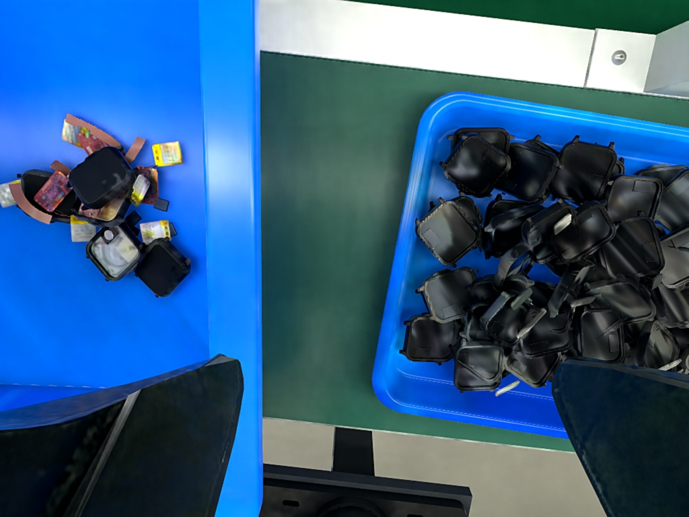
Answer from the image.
Operator: Measure the spot at (541, 483) to the spot at (488, 463), straight line. I need it in mm. Number only.
Robot: 159
Operator: Does the spot at (124, 405) appear deeper in the image than the spot at (366, 171)? Yes or no?
Robot: no
Operator: How far back is the spot at (541, 483) relative to the spot at (574, 167), as seen by the camera? I need it in mm. Number only.
Robot: 912
Operator: Is the spot at (673, 336) farther from the camera than the spot at (488, 463)? Yes or no?
Robot: no
